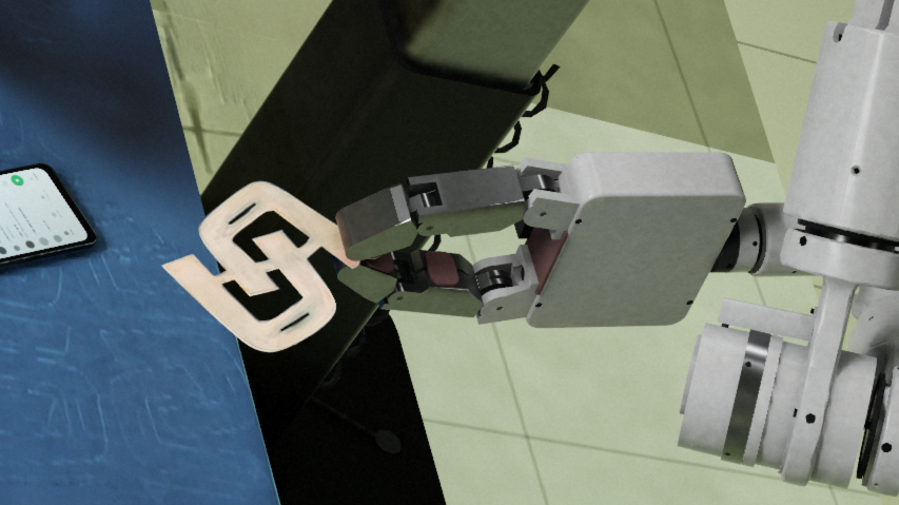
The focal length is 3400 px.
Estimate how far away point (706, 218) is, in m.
2.397
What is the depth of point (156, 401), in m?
2.411
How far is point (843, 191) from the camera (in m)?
2.169
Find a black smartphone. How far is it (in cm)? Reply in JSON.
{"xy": [5, 220], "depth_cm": 243.7}
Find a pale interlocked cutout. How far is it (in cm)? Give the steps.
Pixel: (238, 315)
Edge pixels: (209, 213), (330, 319)
Size in the image = √((330 - 209)² + (319 - 213)²) = 161 px
Actual size ≈ 11.5 cm
Distance = focal length · actual size / size in the image = 3400 · 11.5 / 161 = 242.9 cm
